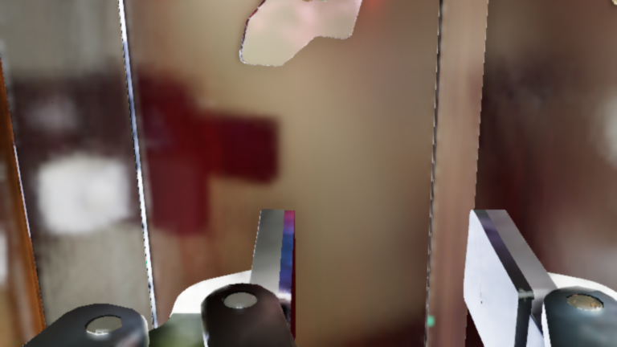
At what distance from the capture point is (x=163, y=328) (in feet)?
0.360

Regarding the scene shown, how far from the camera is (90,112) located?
14.1cm

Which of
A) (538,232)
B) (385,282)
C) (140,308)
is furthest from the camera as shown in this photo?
(538,232)

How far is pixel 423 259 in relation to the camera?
0.208m

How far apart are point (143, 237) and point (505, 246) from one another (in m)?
0.077

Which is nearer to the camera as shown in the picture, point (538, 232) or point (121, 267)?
point (121, 267)

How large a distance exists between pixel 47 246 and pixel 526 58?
15.0 cm

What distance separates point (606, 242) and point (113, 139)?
203 mm

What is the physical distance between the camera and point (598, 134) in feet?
0.820

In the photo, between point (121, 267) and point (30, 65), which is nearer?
point (30, 65)

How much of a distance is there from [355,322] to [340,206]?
1.47 inches

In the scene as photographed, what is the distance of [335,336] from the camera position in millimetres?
197

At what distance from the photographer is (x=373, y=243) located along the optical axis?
19.5 centimetres

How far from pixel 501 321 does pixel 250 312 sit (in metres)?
0.048

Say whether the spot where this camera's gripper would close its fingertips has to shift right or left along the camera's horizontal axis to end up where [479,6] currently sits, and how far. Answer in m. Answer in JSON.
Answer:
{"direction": "right", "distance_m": 0.031}

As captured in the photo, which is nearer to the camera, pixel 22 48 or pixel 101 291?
pixel 22 48

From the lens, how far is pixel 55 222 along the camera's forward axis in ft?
0.470

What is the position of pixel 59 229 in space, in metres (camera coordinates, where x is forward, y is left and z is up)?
(0.144, 0.051, -0.011)

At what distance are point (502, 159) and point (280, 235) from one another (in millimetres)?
113

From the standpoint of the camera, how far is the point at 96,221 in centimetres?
14.8

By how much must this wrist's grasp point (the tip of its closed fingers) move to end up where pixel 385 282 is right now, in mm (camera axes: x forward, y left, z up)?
(48, -6, -14)

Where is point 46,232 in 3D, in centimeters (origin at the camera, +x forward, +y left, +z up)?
(14.3, 5.3, -1.2)

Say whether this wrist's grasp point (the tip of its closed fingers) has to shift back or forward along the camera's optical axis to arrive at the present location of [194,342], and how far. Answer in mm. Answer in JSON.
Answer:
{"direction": "back", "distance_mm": 47}

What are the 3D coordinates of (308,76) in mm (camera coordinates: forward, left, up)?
(168, 0, 23)

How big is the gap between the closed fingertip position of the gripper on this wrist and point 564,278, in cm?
4.1

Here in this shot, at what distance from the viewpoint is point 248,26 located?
6.06 inches

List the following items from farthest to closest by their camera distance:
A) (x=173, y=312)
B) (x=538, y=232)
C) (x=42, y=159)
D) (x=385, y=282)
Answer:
(x=538, y=232)
(x=385, y=282)
(x=42, y=159)
(x=173, y=312)
